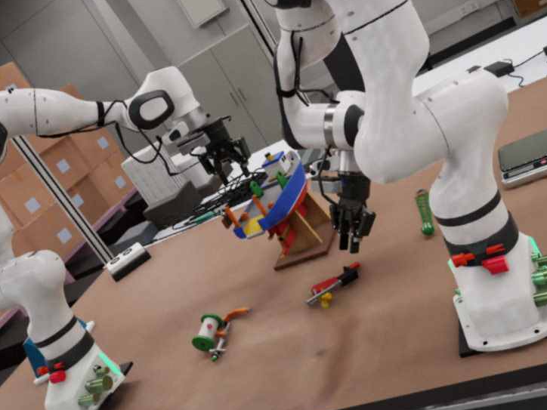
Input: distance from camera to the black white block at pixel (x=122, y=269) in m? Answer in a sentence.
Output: I'd estimate 2.35 m.
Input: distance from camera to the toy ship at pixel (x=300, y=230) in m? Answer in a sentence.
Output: I'd estimate 1.59 m.
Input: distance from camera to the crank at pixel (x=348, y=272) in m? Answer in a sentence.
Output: I'd estimate 1.35 m.
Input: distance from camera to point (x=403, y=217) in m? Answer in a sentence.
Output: I'd estimate 1.50 m.
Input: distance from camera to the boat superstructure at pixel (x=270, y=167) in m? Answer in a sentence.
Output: I'd estimate 1.63 m.
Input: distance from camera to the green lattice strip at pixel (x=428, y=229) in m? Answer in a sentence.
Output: I'd estimate 1.34 m.
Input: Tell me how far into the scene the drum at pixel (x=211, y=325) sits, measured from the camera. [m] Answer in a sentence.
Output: It's about 1.45 m away.
